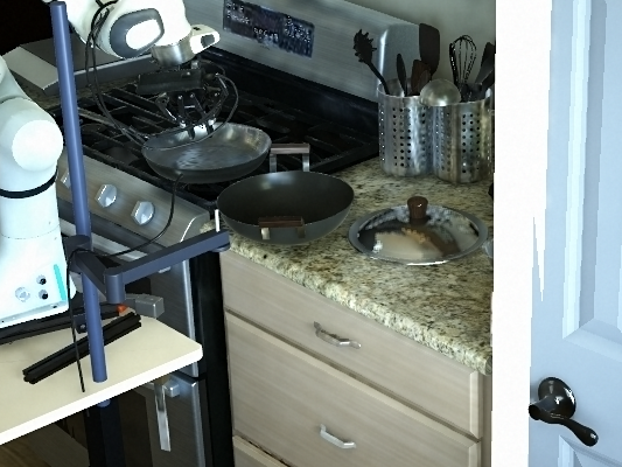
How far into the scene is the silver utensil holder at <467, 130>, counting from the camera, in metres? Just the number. 3.09
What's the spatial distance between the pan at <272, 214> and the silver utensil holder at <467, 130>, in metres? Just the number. 0.43
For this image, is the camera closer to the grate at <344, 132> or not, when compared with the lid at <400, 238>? no
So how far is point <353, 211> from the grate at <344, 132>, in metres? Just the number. 0.40
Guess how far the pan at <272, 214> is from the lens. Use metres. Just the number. 3.04
